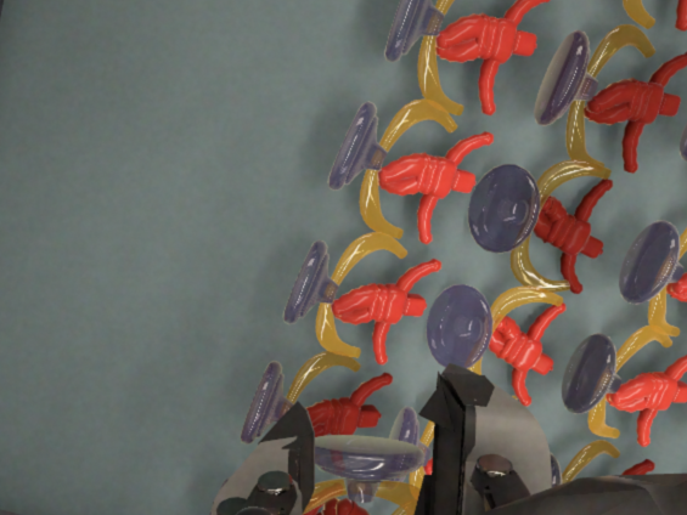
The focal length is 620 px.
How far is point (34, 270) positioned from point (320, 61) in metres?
0.15

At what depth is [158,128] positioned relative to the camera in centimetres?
26.3

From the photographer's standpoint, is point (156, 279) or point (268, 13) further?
point (156, 279)

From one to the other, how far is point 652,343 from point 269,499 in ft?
0.75

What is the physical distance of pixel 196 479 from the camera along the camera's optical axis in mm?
301

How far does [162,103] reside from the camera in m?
0.26

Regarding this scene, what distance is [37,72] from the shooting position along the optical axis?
25.6 cm

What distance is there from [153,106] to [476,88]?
136 millimetres

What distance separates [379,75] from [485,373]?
146mm

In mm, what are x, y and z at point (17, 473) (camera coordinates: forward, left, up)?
(297, 155, -103)

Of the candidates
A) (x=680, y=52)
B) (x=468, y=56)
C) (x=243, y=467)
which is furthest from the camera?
(x=680, y=52)

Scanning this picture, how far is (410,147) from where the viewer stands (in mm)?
268

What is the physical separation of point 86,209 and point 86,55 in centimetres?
6.4

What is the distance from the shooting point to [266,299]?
28.2 centimetres

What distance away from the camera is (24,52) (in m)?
0.25

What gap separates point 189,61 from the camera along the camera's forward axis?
25.7 cm

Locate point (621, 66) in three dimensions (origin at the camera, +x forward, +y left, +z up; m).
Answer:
(0.263, -0.119, 0.082)

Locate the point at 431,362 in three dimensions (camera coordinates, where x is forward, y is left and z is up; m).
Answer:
(0.292, -0.041, -0.050)

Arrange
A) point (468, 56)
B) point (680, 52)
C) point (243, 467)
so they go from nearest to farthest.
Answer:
1. point (243, 467)
2. point (468, 56)
3. point (680, 52)

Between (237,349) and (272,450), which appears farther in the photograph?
(237,349)

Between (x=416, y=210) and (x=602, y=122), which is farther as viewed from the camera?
(x=416, y=210)

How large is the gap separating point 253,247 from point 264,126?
0.05 m

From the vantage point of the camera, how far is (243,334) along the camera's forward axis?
28.5 cm
